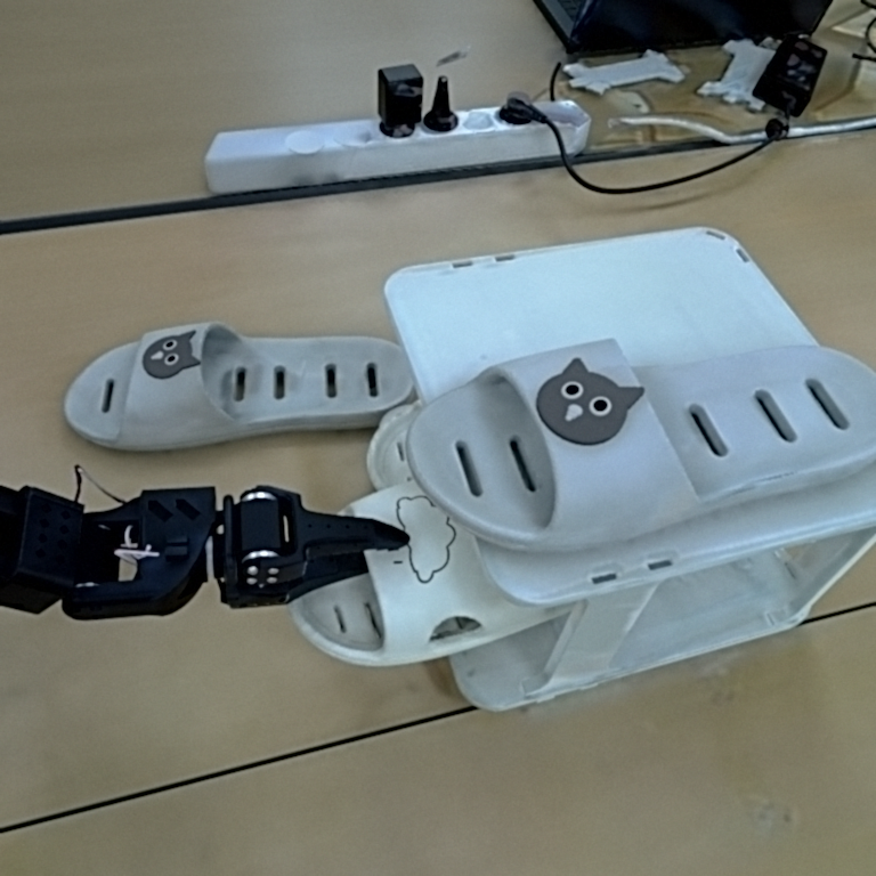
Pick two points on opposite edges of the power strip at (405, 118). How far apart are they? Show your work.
True size ≈ 38.0 cm
Endpoints: (214, 138), (574, 102)
Size in the image = sqrt((574 - 214)^2 + (138 - 102)^2) = 362 px
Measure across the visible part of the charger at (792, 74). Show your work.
True size ≈ 6.1 cm
Endpoints: (769, 62), (815, 86)
Size in the image = sqrt((815 - 769)^2 + (86 - 62)^2) = 52 px
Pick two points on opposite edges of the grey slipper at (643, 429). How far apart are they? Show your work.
True size ≈ 8.2 cm
Endpoints: (629, 363), (665, 526)
Size in the image = sqrt((665 - 629)^2 + (526 - 363)^2) = 167 px
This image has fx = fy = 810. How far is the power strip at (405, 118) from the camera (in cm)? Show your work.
Depth = focal length * true size / size in the image = 810 * 38.0 / 362 = 85.0 cm
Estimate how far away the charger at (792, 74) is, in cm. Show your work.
Depth = focal length * true size / size in the image = 810 * 6.1 / 52 = 95.0 cm
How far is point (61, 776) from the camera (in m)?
0.48
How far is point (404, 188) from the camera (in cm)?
84.1
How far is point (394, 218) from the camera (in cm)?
81.1
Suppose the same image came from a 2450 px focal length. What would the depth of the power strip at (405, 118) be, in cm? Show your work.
Depth = focal length * true size / size in the image = 2450 * 38.0 / 362 = 257.2 cm
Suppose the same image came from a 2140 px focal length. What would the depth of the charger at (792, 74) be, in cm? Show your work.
Depth = focal length * true size / size in the image = 2140 * 6.1 / 52 = 251.0 cm
